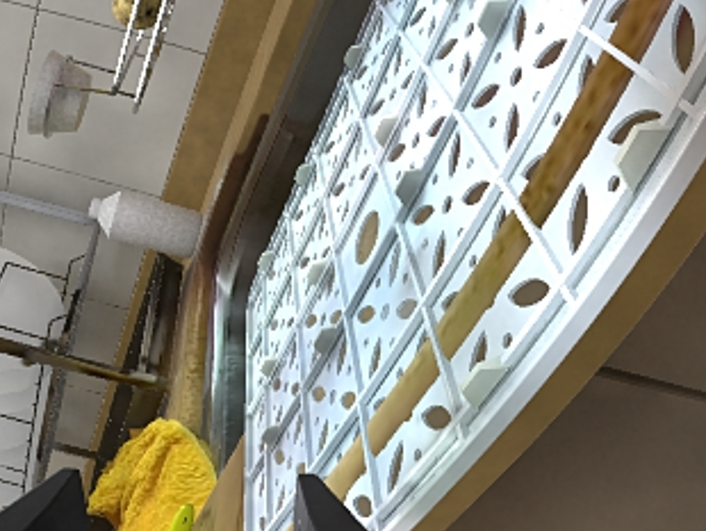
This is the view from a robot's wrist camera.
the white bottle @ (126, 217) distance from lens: 70.0 centimeters
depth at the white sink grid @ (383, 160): 22.9 centimeters
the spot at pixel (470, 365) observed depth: 14.4 centimeters
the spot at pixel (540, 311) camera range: 12.1 centimeters
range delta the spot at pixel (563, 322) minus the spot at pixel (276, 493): -12.6 centimeters
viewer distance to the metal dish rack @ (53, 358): 57.5 centimeters
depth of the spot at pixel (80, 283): 67.1 centimeters
